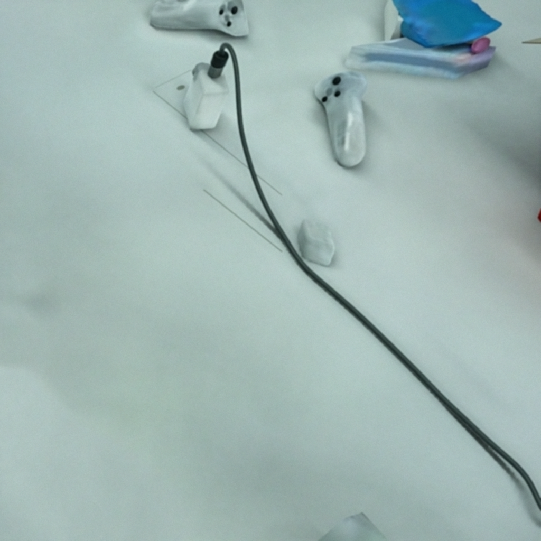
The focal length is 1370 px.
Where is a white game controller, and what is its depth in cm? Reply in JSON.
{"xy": [333, 93], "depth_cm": 167.4}
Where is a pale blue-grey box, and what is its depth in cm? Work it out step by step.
Position in the image: (452, 68)
Edge pixels: (349, 51), (488, 64)
Apparent span = sqrt((488 - 349)**2 + (64 - 51)**2) = 140 px
Real span ~ 18.7 cm
Distance = focal length * real span / apparent span = 1370 * 18.7 / 140 = 183.0 cm
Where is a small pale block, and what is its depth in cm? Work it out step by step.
Position in the image: (310, 243)
Edge pixels: (309, 260), (322, 224)
Apparent span = sqrt((322 - 309)**2 + (260 - 224)**2) = 38 px
Real span ~ 4.5 cm
Distance = focal length * real span / apparent span = 1370 * 4.5 / 38 = 162.2 cm
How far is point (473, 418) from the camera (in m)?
1.412
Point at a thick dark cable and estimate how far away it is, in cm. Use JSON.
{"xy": [237, 84], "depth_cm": 153.7}
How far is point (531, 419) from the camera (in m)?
1.420
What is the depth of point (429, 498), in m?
1.341
